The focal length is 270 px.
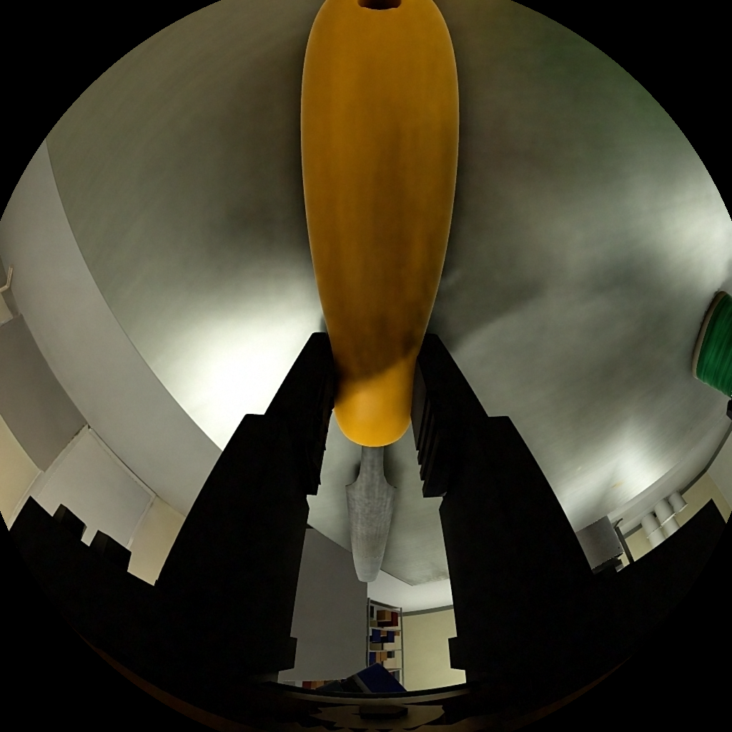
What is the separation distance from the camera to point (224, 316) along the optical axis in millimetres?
71

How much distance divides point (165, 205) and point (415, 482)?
135 millimetres

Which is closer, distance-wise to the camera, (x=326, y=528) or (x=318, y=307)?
(x=318, y=307)

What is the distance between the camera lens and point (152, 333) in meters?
0.07

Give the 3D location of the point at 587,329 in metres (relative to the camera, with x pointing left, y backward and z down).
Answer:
(-0.075, -0.070, -0.012)

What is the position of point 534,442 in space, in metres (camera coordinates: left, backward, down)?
(-0.070, -0.095, 0.032)

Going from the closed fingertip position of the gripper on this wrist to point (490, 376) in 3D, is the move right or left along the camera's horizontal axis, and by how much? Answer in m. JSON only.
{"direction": "right", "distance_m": 0.037}

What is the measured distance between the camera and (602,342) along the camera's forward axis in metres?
0.07

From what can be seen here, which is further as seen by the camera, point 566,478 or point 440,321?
point 566,478

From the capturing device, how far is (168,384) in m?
0.08

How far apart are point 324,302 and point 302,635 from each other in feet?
5.78

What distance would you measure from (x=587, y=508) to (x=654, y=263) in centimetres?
18.4

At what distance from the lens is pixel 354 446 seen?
95mm

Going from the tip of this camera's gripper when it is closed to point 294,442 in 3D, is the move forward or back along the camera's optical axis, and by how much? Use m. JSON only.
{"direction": "back", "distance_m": 0.035}

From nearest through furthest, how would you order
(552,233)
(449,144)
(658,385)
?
1. (449,144)
2. (552,233)
3. (658,385)

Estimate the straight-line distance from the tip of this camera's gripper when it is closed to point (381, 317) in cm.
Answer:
2.6

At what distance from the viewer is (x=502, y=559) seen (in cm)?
2.0

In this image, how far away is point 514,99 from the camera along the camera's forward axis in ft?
0.12

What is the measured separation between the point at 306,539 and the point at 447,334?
5.882 feet

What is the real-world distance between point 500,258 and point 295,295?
0.06m

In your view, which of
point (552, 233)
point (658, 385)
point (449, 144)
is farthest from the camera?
point (658, 385)

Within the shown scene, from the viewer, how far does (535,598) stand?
0.01 meters

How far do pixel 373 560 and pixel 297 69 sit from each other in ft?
0.73

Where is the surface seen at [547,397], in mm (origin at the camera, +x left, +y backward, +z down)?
(-66, -84, 11)

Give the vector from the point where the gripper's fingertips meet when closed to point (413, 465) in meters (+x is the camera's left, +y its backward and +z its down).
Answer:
(-0.016, -0.028, 0.040)

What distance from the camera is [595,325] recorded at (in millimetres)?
69
